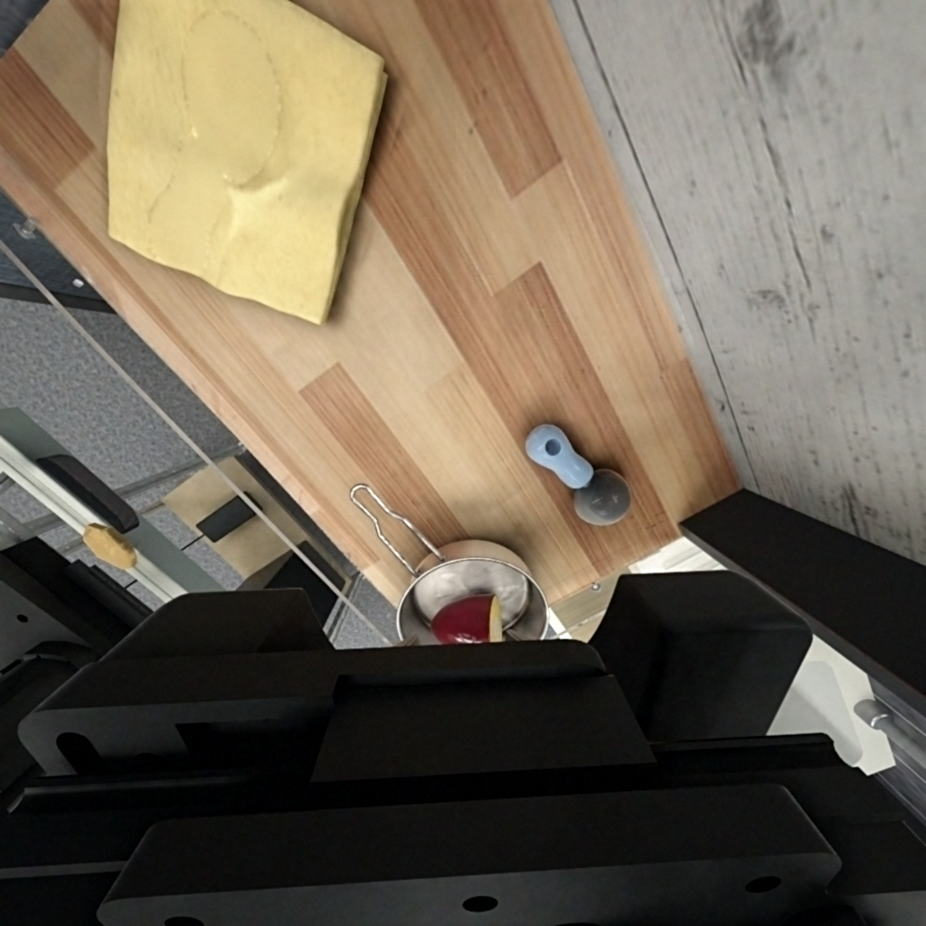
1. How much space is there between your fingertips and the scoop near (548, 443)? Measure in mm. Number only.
117
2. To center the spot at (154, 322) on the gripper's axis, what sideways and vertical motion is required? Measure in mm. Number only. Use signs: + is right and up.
[-164, 140]
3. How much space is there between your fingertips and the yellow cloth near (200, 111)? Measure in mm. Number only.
260
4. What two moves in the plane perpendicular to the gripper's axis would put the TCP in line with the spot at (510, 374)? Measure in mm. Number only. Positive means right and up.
[31, 112]
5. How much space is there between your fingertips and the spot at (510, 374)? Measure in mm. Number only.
141
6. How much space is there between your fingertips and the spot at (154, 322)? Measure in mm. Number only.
231
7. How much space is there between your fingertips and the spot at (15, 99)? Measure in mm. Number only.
315
